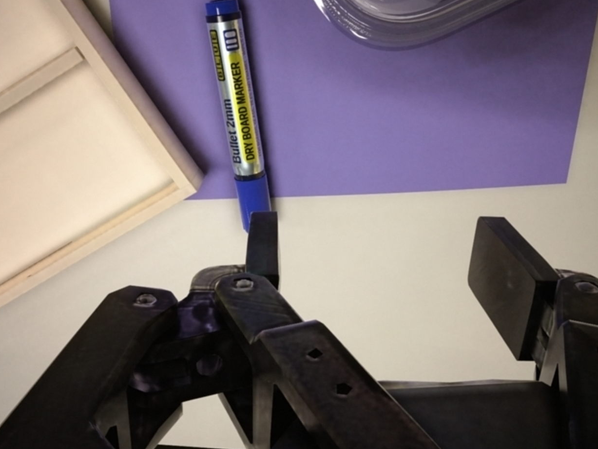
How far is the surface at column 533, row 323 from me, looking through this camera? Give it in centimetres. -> 13.6 centimetres.
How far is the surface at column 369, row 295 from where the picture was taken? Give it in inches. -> 15.6 inches, roughly.
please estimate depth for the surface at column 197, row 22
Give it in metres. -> The surface at column 197, row 22 sits about 0.316 metres away.
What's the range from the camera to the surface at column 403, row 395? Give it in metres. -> 0.096 metres.
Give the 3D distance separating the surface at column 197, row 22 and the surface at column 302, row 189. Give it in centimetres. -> That's roughly 11.0 centimetres.
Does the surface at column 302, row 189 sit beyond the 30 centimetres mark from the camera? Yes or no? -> Yes
